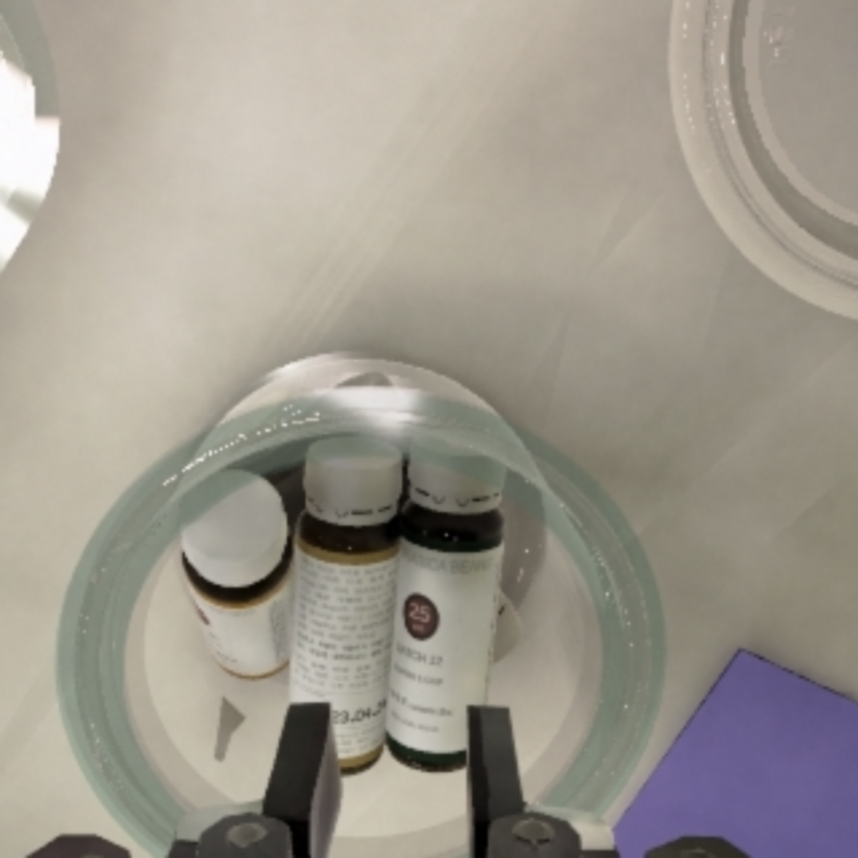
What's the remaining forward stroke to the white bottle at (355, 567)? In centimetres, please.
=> 7.0
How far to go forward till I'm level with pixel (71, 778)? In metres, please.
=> 0.124
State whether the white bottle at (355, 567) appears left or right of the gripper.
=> left
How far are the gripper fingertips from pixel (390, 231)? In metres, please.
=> 0.135
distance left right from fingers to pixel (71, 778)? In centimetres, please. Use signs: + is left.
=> 9.5
